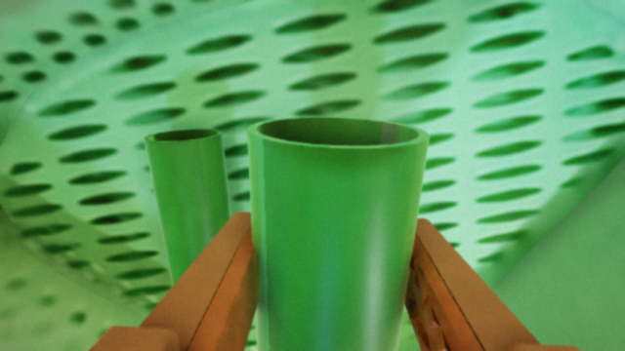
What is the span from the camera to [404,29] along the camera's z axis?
12.5cm

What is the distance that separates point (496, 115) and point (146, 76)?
0.520 feet

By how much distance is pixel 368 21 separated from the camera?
0.410 feet

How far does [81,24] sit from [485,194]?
190mm

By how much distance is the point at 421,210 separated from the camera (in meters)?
0.15

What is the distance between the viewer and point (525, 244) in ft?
0.51

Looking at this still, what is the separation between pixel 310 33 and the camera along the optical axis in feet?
0.42

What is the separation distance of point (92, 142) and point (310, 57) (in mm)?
113

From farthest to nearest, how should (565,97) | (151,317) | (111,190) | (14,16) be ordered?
(111,190)
(565,97)
(14,16)
(151,317)

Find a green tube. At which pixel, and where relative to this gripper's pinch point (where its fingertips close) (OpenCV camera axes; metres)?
(342, 209), offset (0.000, -0.011, -0.026)

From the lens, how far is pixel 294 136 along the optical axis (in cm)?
6.4

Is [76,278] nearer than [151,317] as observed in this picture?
No

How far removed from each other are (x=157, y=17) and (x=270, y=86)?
0.05 meters

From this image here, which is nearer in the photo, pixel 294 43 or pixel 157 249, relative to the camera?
pixel 294 43

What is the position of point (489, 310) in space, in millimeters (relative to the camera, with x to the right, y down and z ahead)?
(23, 18, 39)

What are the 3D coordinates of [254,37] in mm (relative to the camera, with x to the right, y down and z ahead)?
(-25, -59, 128)

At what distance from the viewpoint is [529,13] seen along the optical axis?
0.12m

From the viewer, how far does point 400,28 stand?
0.411 ft
